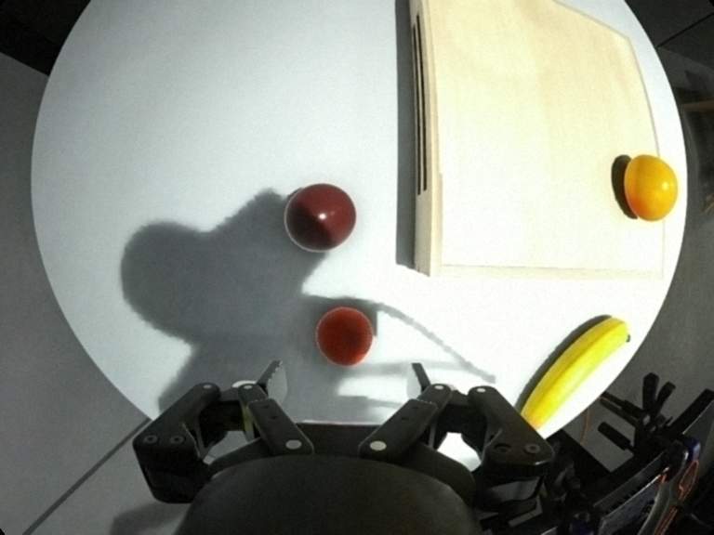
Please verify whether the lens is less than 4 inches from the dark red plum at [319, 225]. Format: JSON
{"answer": false}
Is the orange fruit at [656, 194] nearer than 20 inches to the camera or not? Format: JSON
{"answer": true}
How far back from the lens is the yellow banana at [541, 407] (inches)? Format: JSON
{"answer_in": 9.4}
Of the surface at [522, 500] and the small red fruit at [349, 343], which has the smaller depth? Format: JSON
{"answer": "surface at [522, 500]"}
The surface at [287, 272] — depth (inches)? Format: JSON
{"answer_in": 10.0}
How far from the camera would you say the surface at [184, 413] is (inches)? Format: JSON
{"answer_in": 3.8}
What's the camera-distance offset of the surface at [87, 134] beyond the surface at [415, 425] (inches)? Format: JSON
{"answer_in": 5.8}
